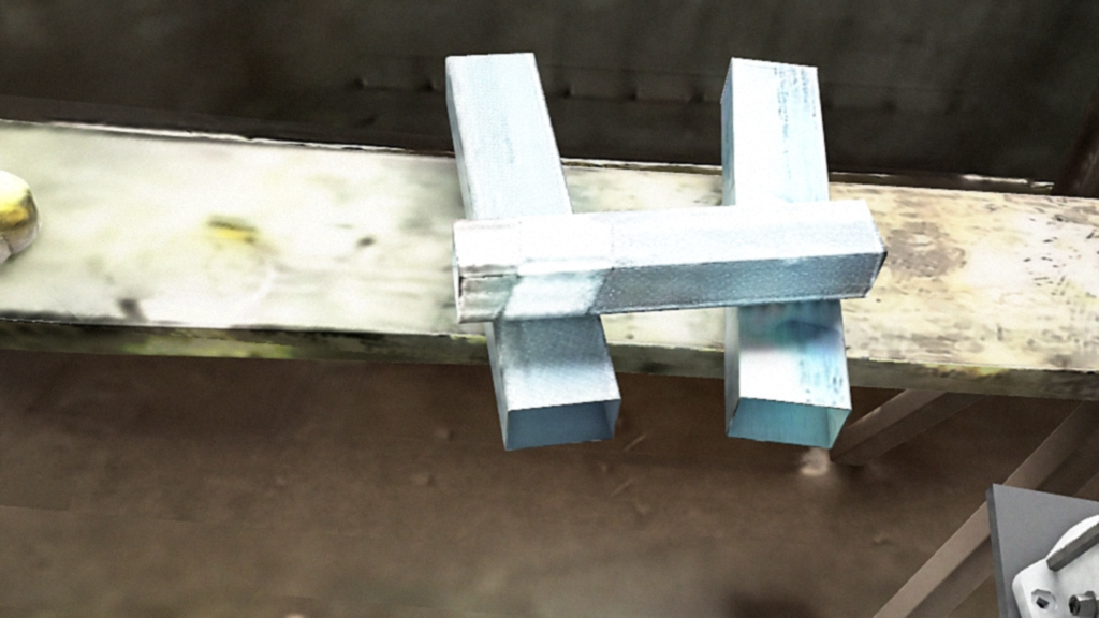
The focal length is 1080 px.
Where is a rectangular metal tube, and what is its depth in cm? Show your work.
Pixel: (765, 369)
Edge pixels: (785, 303), (789, 444)
Size in pixels = √((789 - 785)² + (444 - 303)²) = 141 px
Real size ≈ 9.9 cm
Distance from the camera = focal length · real size / size in pixels = 1080 · 9.9 / 141 = 75.8 cm
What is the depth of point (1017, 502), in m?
0.729
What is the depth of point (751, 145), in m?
0.870
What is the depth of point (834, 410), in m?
0.753
